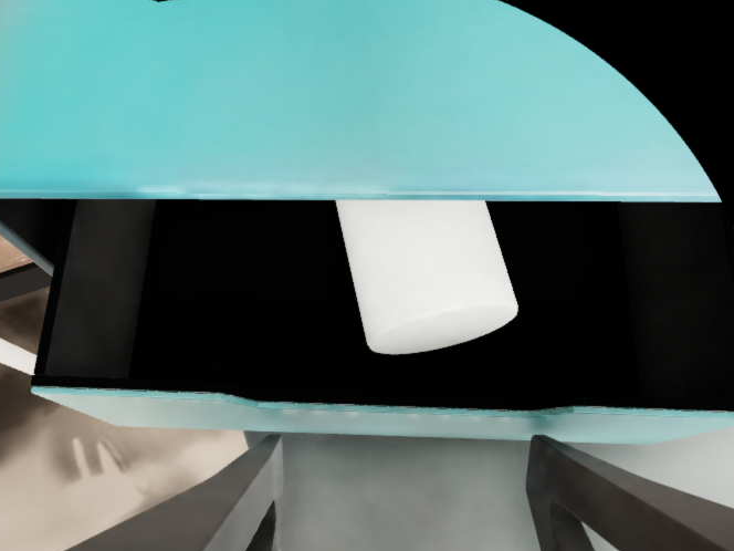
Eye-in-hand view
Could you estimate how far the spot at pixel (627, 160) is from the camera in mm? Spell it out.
Ninety-five millimetres
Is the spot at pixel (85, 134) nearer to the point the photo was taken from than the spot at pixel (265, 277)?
Yes
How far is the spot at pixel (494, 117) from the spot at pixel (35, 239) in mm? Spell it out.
Eighty-nine millimetres
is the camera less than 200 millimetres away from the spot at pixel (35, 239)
Yes
